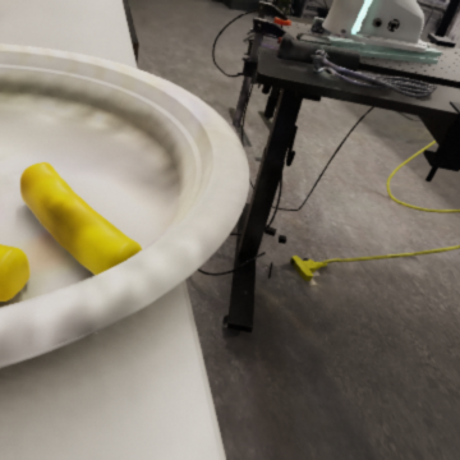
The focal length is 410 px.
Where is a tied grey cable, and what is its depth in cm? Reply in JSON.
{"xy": [408, 86], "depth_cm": 71.9}
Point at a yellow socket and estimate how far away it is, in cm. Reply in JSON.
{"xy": [304, 271], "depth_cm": 141.3}
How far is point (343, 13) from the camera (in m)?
0.852
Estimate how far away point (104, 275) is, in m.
0.086
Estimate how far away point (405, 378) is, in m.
1.160
